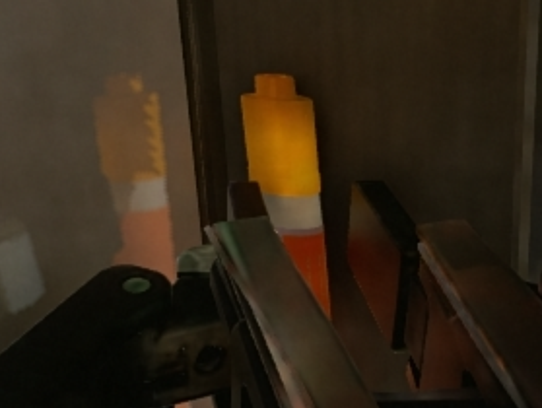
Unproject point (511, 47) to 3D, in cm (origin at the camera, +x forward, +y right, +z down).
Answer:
(16.2, 5.3, -3.5)

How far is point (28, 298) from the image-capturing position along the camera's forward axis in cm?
12.4

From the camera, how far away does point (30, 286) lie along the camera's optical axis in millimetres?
125

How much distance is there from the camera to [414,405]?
0.315ft

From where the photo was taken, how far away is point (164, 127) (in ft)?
0.548

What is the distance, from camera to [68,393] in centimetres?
9.4

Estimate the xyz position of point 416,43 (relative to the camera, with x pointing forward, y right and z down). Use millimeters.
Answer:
(169, 34, -38)

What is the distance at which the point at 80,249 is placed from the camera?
0.454 ft

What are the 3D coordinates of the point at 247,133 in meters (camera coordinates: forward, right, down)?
(0.176, -0.006, -0.018)

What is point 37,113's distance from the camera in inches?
4.82

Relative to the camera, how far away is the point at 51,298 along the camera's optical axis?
13.1 cm

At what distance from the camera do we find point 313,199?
7.09 inches
